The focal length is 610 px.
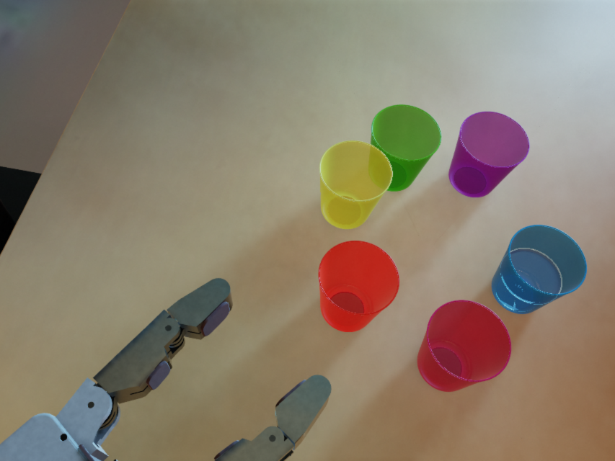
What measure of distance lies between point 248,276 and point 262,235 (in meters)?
0.055

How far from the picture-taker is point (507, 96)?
2.740 ft

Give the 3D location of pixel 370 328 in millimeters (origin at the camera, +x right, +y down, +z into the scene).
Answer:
(67, 105, 653)

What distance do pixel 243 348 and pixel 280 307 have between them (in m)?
0.061

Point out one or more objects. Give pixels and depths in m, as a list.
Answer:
- purple plastic cup (485, 146): 0.748 m
- pink plastic cup (472, 328): 0.617 m
- yellow plastic cup (347, 173): 0.711 m
- red plastic cup (347, 268): 0.646 m
- blue plastic cup (557, 273): 0.659 m
- green plastic cup (395, 137): 0.740 m

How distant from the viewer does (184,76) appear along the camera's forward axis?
0.800 metres

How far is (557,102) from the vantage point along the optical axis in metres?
0.838

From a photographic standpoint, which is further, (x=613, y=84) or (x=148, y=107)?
(x=613, y=84)

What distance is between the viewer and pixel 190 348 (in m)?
0.623

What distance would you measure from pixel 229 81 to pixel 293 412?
19.20 inches

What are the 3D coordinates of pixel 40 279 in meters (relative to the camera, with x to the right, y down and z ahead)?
(-0.286, 0.053, 0.643)

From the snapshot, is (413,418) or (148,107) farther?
(148,107)

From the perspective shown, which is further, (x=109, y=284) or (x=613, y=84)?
(x=613, y=84)

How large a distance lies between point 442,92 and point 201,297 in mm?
487

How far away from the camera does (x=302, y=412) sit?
0.460 m

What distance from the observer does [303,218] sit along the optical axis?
0.712 m

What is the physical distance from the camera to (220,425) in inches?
23.19

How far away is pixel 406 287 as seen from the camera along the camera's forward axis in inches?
26.80
